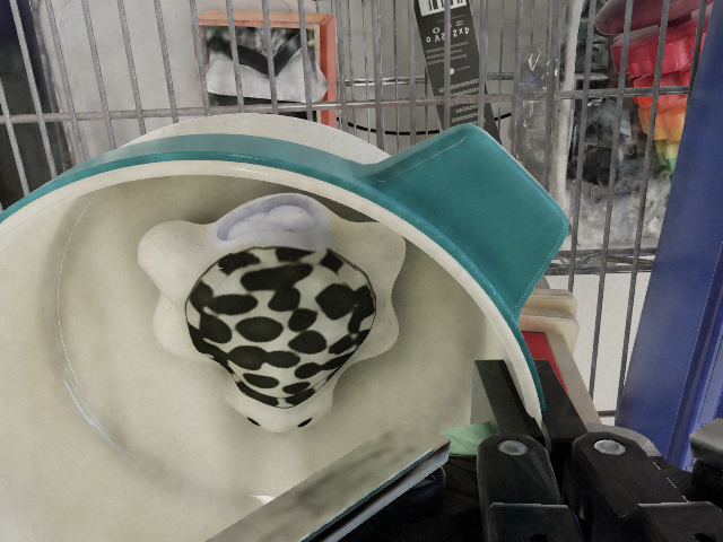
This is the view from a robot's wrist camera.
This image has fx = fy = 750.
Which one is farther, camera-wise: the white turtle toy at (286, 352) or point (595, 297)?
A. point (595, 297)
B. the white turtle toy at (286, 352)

A

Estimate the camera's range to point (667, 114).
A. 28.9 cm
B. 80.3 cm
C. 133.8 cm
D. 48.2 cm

B

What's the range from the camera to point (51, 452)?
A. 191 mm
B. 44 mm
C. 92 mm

A

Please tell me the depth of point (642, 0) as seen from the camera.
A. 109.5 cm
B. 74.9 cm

B

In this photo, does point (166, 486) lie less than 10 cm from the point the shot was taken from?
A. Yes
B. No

B

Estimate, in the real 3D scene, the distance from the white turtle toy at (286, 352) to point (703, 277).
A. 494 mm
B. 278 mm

B

